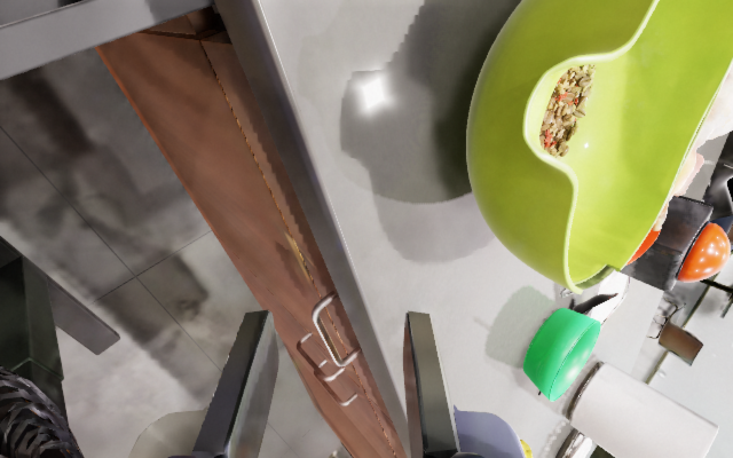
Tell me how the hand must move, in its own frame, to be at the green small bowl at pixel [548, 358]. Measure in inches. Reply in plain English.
Measured from the fingertips in the gripper frame, the green small bowl at pixel [548, 358] lies 8.9 in to the right, 11.4 in down and 9.2 in forward.
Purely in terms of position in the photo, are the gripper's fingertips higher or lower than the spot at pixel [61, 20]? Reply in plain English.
In the photo, the gripper's fingertips appear lower than the spot at pixel [61, 20].
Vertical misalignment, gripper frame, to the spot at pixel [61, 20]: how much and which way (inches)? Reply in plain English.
The up/down offset of the spot at pixel [61, 20] from the tool axis, in the gripper's frame, is 2.9 in up.
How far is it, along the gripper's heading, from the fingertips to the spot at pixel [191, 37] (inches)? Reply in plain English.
For the fingertips to be even with the spot at pixel [191, 37], the arm must advance 9.2 in.
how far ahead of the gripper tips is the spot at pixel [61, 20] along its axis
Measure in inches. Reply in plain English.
The remaining forward travel before the fingers are even with the spot at pixel [61, 20] is 3.6 in.
